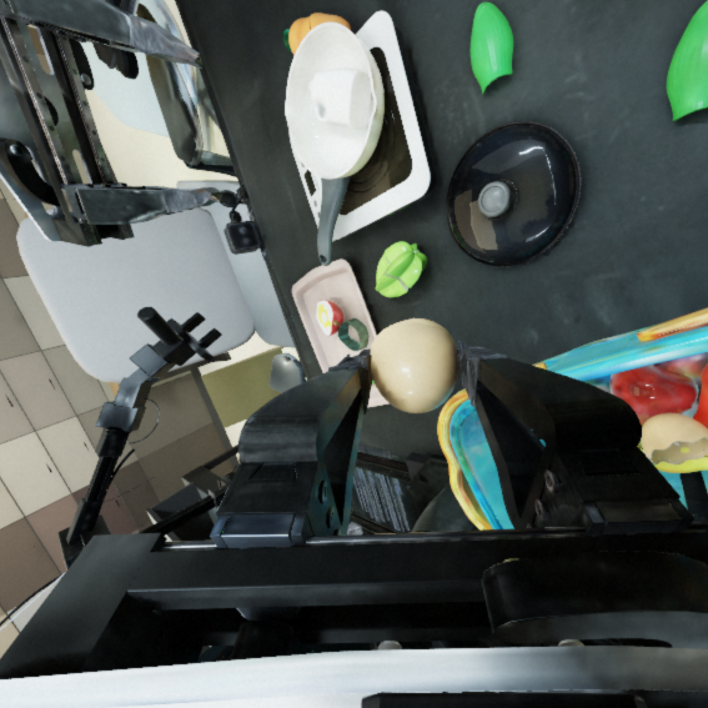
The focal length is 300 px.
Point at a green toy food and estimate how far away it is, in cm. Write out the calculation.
Location: (401, 252)
Endpoints: (394, 275), (415, 243)
Apparent size = √((415 - 394)² + (275 - 243)²) = 38 px
Physical size ≈ 4.2 cm
Distance = focal length × physical size / apparent size = 300 × 4.2 / 38 = 33.2 cm
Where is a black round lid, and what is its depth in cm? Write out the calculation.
Location: (540, 187)
Endpoints: (469, 149), (557, 238)
Apparent size = √((557 - 469)² + (238 - 149)²) = 125 px
Physical size ≈ 11.3 cm
Distance = focal length × physical size / apparent size = 300 × 11.3 / 125 = 27.1 cm
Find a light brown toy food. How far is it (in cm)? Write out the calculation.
Location: (408, 383)
Endpoints: (414, 318), (414, 413)
Apparent size = 413 - 318 = 95 px
Physical size ≈ 4.2 cm
Distance = focal length × physical size / apparent size = 300 × 4.2 / 95 = 13.3 cm
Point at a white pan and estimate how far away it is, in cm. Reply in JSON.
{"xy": [309, 140], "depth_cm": 33.4}
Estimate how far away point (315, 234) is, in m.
0.445
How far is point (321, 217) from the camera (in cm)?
33.1
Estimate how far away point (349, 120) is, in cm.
27.8
